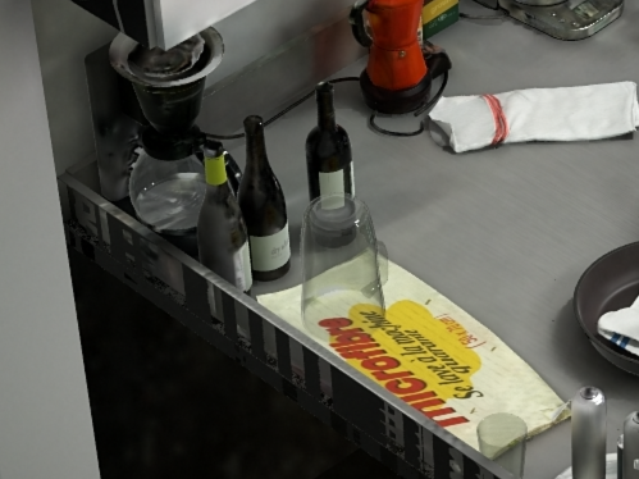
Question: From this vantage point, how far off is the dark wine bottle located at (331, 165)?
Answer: 4.59 meters, roughly.

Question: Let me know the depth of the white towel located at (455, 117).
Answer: About 4.94 meters from the camera.

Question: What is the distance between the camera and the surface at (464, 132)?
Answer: That's 4.90 meters.

